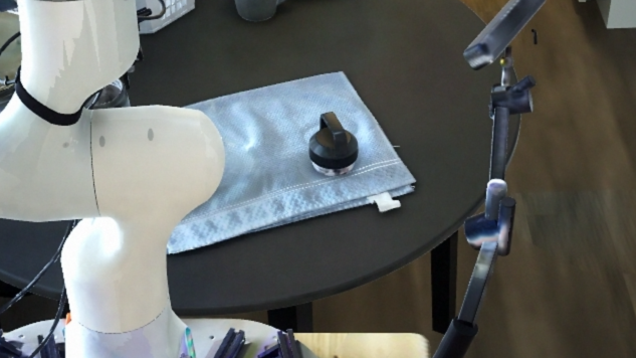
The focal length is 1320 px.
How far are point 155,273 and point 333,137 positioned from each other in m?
0.703

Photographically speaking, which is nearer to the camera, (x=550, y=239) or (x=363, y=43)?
(x=363, y=43)

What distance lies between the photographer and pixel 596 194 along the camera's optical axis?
3206 mm

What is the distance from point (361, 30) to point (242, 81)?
0.261 meters

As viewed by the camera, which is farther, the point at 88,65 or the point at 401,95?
the point at 401,95

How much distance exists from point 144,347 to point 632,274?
70.69 inches

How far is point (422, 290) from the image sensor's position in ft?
9.698

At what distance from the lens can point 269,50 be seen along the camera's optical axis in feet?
7.687

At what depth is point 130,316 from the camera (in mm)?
1413

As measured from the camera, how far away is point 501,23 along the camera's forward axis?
1501 mm

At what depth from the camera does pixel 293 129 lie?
2159 mm

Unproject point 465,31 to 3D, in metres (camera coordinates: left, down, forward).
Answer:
(-0.268, -0.267, 2.386)

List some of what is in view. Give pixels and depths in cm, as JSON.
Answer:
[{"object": "black lid", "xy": [330, 153], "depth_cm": 203.5}]

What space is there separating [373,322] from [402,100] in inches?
31.17

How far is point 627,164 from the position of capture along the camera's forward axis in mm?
3295

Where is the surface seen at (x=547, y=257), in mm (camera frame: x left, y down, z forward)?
(-530, 182, 3034)

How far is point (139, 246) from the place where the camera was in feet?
4.423

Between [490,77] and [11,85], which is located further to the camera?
[490,77]
